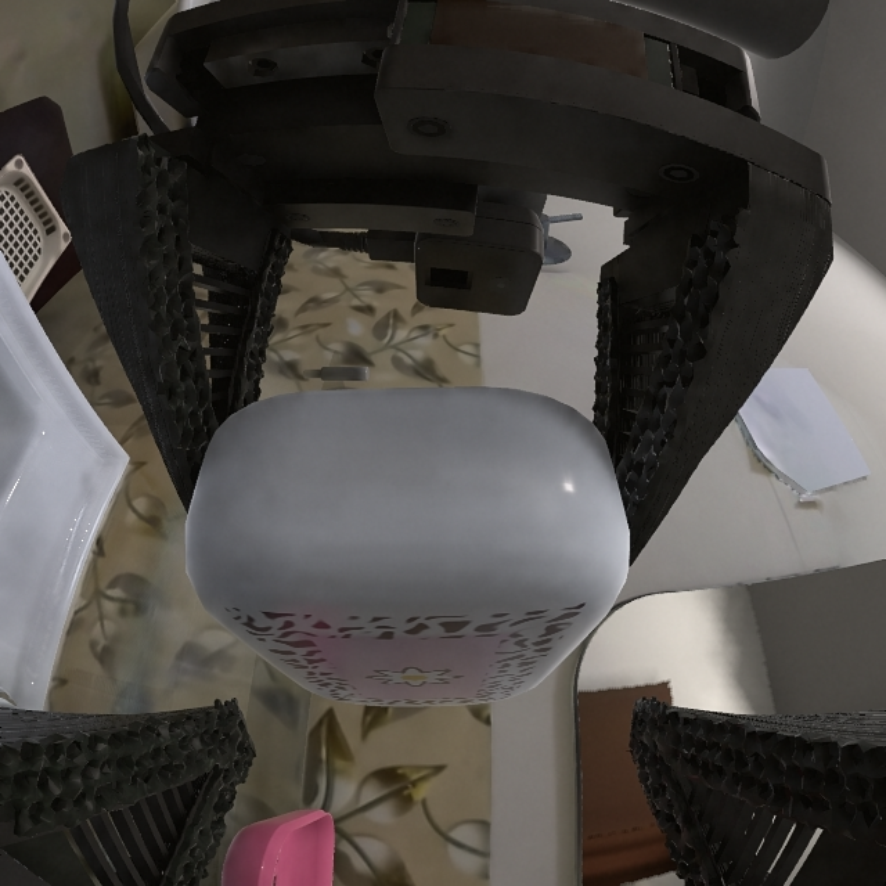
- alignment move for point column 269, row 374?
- 0.188 metres to the left and 0.163 metres up.
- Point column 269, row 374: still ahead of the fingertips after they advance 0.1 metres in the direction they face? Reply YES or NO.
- YES.
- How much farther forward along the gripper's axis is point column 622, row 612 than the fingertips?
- 0.204 metres.
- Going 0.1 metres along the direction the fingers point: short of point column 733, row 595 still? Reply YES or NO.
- YES.
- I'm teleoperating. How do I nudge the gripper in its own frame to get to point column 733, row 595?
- 0.234 metres to the right, 0.043 metres down and 0.206 metres forward.
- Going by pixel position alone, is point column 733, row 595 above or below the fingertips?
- Above.
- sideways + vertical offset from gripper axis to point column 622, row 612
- 0.130 metres to the right and 0.043 metres down.
